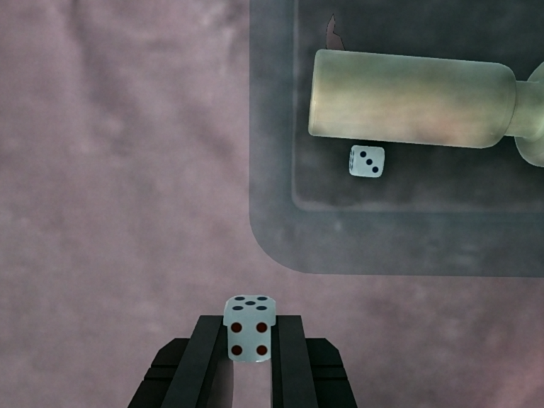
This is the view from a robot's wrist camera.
### Is the gap between the camera and the white die at [248, 340] smaller than 20 centimeters?
yes

### how far between the surface at [119, 275] and the white die at [248, 340]
Reply in plain English.
Close to 10.8 centimeters.

### Need the closer of the surface at [119, 275] and the surface at [500, 133] to the camera. Reply in plain English.
The surface at [500, 133] is the nearer one.

### distance camera the surface at [180, 321]
Reply in plain English.
I'd estimate 17.7 centimeters.

### Can you tell how far the surface at [379, 156] is from the camera? Reply in plain English.
15.1 centimeters from the camera.

### What distance separates the surface at [32, 263] from the camera? Reply in plain English.
Estimated at 17.5 centimeters.

### How far off is the surface at [89, 373] from whoever took this picture? Reply in plain English.
The camera is 18.3 centimeters from the surface at [89, 373].

